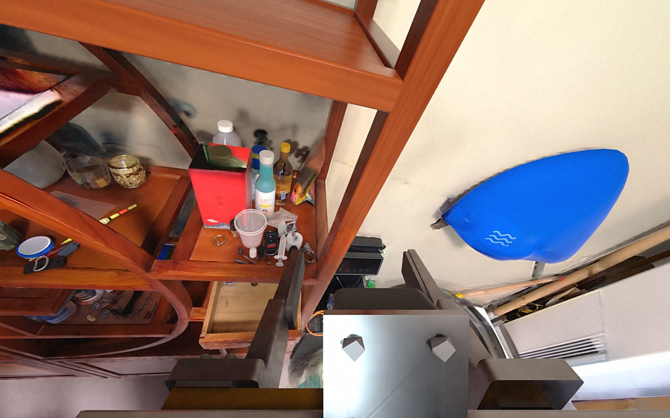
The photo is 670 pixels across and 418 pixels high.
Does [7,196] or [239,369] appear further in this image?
[7,196]

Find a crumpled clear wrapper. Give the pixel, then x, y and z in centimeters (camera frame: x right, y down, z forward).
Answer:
[273,221], at (-14.5, 2.9, 54.0)

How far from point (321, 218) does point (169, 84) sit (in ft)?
1.548

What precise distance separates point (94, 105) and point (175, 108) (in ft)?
0.614

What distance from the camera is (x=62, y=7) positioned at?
5.79 inches

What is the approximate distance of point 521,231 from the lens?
819 millimetres

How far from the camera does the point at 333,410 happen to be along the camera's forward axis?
43mm

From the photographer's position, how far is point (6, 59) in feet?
1.385

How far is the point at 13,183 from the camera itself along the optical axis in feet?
0.886

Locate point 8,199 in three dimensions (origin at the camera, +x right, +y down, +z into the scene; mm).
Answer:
(-376, -11, 263)

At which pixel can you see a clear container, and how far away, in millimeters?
(97, 177), 544 millimeters

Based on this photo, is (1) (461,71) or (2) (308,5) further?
(1) (461,71)

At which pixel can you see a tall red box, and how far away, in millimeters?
(229, 192), 432 millimeters

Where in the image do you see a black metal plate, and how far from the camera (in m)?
[43,263], 0.429 m

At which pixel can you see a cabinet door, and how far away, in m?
(8,366), 0.914 m

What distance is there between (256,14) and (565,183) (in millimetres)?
947

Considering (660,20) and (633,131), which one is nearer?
(660,20)

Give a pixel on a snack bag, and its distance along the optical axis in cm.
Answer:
(306,173), 54.4 cm

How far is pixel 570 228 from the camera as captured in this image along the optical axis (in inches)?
32.35

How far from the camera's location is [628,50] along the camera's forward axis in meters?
0.528

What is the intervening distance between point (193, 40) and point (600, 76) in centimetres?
88.4

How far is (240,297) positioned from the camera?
655 millimetres

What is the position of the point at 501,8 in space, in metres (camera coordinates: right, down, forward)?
(0.333, -0.402, 0.458)
